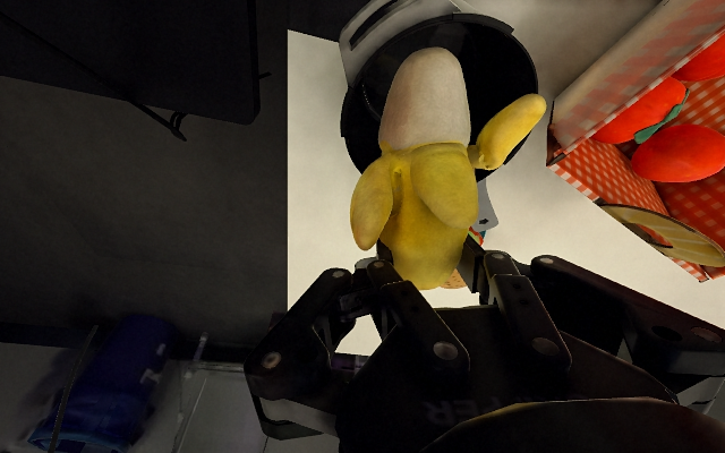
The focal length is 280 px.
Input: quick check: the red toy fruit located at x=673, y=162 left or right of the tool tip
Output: right
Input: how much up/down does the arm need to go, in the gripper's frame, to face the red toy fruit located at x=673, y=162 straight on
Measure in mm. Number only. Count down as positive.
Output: -42
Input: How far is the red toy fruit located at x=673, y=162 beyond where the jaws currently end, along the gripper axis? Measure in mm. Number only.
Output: 51
